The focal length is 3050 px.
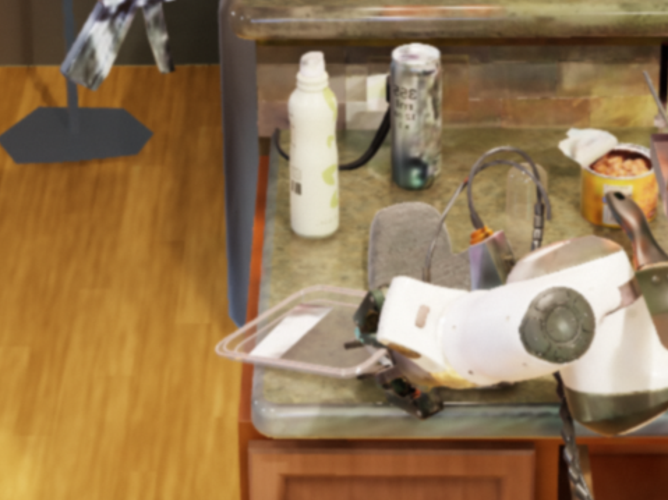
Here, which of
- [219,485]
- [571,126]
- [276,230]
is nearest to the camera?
[276,230]

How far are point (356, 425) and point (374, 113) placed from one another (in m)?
0.627

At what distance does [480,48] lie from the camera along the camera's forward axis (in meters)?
3.442

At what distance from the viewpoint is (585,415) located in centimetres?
276.4

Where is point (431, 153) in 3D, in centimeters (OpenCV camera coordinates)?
(10.6, -10.5, 332.6)

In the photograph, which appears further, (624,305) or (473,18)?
(473,18)

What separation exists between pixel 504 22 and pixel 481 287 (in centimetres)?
59.7

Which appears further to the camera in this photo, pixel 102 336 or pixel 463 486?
pixel 102 336

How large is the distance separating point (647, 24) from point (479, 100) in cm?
22.5

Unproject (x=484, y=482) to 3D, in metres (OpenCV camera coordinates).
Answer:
(0.148, 0.230, 3.004)

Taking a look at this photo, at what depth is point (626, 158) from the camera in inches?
130.32

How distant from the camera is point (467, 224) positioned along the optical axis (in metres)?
3.275

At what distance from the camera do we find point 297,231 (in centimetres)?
324.8

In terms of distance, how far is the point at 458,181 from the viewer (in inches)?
132.55

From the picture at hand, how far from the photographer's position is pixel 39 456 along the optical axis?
4.609 m

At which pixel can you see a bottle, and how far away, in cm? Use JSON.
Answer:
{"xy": [315, 100], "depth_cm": 317.4}

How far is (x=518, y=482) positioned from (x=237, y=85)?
5.828 ft

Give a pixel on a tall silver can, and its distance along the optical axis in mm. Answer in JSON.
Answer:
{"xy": [416, 160], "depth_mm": 3324}

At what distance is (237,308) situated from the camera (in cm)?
486.6
